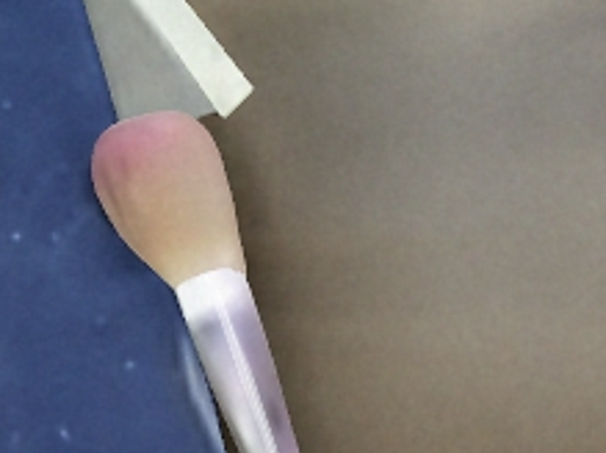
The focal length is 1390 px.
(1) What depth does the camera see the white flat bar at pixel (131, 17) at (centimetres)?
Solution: Approx. 27.8 cm.
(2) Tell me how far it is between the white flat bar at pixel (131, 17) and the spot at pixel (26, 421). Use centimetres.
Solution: Approx. 7.9 cm.
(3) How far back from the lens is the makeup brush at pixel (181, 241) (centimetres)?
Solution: Approx. 25.8 cm.
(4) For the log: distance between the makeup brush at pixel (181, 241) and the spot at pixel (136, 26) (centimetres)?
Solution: Approx. 4.7 cm.
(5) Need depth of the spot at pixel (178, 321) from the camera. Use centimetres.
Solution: Approx. 27.0 cm.
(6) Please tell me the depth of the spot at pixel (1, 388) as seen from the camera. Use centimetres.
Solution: Approx. 27.3 cm.
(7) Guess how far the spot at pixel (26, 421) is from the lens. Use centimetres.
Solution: Approx. 27.2 cm.
